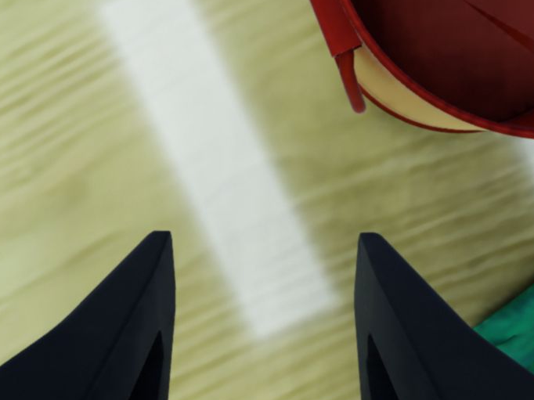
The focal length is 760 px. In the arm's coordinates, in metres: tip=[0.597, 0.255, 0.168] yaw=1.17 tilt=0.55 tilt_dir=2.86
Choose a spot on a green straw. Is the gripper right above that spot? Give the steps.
Green straw: at (512, 318)
Spot straight below the gripper: (298, 182)
Gap right in the picture ≈ 0.073 m
Gap up in the picture ≈ -0.045 m
Picture right, in the arm's axes = (cos(yaw), sin(yaw)) = (cos(1.17), sin(1.17)) = (0.390, 0.921)
Picture up, in the arm's axes = (-sin(yaw), cos(yaw)) = (-0.921, 0.390)
Move = gap right × picture right + gap up × picture up = 0.073 × (0.390, 0.921) + (-0.045) × (-0.921, 0.390) = (0.070, 0.050) m
Goal = tip + move = (0.597, 0.255) + (0.070, 0.050) = (0.667, 0.305) m
Distance to move = √(0.070² + 0.050²) = 0.086 m
Lined up (within 0.02 m)? 0.086 ≥ 0.02, so no
